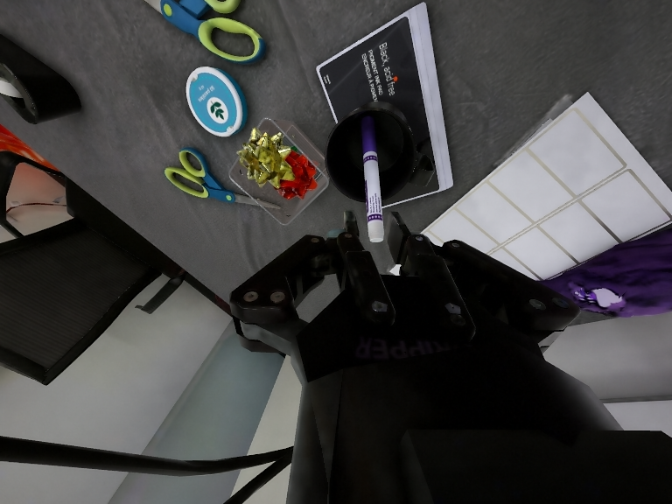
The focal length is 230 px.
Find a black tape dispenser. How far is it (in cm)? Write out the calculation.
Pixel: (42, 97)
Opposite edges: (14, 110), (46, 64)
Span in the image = sqrt((46 - 14)^2 + (110 - 64)^2) = 56 px
Actual span: about 8.0 cm
Distance = focal length * actual span / span in the image = 230 * 8.0 / 56 = 32.9 cm
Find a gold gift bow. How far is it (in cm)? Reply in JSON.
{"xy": [257, 156], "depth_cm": 24.9}
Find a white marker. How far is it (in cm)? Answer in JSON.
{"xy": [376, 201], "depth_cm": 21.1}
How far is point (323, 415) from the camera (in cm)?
4.8
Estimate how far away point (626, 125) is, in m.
0.246
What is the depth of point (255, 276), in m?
0.093
